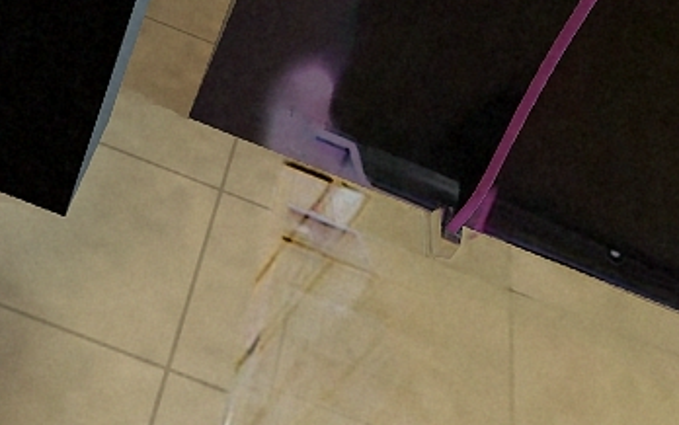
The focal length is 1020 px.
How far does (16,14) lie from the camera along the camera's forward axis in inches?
50.07

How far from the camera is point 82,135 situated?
1.402 meters

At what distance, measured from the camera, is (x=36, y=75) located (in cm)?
133.7

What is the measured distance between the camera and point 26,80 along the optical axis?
1.345m

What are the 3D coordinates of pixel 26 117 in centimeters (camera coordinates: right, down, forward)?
(-44.3, -13.3, 139.1)

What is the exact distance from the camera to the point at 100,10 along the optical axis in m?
1.255

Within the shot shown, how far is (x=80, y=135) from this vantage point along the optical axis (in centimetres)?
140.2

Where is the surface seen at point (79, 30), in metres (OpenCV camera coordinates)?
(-0.337, -0.237, 1.279)

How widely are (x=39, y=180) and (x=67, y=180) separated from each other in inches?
1.75

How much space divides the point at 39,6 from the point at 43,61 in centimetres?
8.7

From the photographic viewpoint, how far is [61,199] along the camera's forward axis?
149.5 cm

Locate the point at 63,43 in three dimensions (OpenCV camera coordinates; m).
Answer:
(-0.363, -0.222, 1.296)

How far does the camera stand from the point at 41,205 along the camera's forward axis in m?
1.508

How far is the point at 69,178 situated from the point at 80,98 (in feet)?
0.514

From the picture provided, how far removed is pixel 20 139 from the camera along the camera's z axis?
1.420 m
